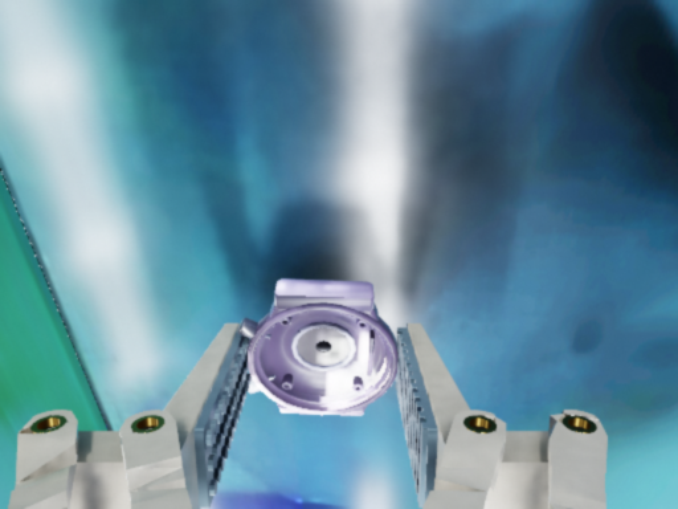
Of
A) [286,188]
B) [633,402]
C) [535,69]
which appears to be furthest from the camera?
[633,402]

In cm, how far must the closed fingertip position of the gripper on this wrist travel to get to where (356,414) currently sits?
2.4

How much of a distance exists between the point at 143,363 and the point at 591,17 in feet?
0.599

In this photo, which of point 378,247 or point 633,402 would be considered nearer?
point 378,247

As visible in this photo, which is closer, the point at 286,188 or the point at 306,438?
the point at 286,188

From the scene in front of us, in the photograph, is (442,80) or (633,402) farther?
(633,402)

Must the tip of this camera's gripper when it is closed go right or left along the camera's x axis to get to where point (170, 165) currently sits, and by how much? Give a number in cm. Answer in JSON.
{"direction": "left", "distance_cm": 4.4}

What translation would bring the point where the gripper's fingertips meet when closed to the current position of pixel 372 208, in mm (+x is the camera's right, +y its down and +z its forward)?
(15, -44, 0)

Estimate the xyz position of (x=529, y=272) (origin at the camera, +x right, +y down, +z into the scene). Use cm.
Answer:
(6.1, 0.6, 18.1)

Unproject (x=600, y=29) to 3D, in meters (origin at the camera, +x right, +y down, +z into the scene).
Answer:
(0.064, -0.055, 0.138)

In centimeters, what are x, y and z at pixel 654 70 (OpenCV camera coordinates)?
(8.0, -4.6, 14.4)

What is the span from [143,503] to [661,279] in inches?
6.55

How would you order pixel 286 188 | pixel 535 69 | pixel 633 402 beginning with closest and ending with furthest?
1. pixel 535 69
2. pixel 286 188
3. pixel 633 402

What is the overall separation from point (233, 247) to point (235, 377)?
0.050 metres

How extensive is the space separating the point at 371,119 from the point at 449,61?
0.025 meters

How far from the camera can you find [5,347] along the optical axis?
0.690 ft

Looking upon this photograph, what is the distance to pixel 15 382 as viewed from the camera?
0.221 m

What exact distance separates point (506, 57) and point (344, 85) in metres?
0.041

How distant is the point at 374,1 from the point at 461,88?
0.103ft

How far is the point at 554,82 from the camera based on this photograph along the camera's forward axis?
146 millimetres

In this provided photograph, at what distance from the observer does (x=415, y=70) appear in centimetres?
14.6

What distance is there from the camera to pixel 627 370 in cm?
20.5

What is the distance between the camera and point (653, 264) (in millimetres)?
178

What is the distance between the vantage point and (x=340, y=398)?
0.578ft

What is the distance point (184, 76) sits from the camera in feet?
0.488

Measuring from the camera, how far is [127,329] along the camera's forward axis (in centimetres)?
20.3

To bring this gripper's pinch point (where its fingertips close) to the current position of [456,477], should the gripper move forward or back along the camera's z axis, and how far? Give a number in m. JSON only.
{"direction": "back", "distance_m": 0.079}
